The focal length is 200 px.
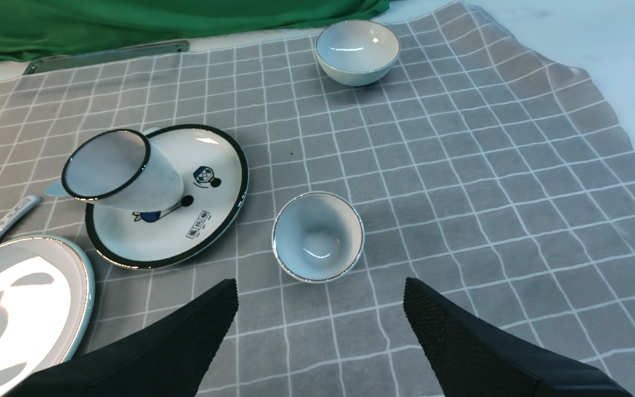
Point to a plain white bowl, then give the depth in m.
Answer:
[363, 47], 0.337 m

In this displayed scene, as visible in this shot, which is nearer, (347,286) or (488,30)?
(347,286)

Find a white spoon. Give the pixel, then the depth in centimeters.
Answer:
(1, 225), 25.5 centimeters

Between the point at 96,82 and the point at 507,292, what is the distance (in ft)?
2.19

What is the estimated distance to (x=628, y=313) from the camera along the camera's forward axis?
17.9 cm

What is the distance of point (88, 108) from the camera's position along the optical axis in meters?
0.34

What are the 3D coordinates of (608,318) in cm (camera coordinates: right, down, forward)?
(28.5, 11.8, 17.9)

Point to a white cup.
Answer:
(112, 154)

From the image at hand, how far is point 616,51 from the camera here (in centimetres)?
32.1

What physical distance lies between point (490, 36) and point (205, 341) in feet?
1.76

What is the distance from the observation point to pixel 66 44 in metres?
0.38

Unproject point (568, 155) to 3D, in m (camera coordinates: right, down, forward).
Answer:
(0.334, -0.055, 0.250)

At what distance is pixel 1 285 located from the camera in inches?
8.94

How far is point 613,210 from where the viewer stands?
0.22 m

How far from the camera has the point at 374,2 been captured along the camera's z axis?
0.39 m

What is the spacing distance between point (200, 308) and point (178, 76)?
416 millimetres

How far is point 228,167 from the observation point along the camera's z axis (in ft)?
0.88

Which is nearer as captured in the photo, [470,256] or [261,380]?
[261,380]

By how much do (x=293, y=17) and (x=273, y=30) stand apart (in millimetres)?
44

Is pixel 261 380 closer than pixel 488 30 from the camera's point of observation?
Yes
